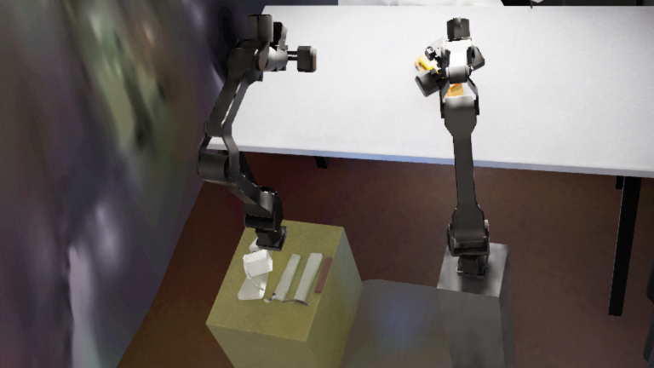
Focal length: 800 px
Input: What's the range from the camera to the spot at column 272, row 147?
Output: 2.20 m
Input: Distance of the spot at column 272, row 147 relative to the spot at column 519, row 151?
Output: 0.66 m
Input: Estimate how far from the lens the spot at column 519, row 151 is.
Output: 2.01 m
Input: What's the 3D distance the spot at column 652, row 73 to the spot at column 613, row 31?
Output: 0.19 m
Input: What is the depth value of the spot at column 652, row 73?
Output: 2.08 m
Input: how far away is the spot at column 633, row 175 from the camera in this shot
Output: 1.92 m
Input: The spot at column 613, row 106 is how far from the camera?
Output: 2.03 m
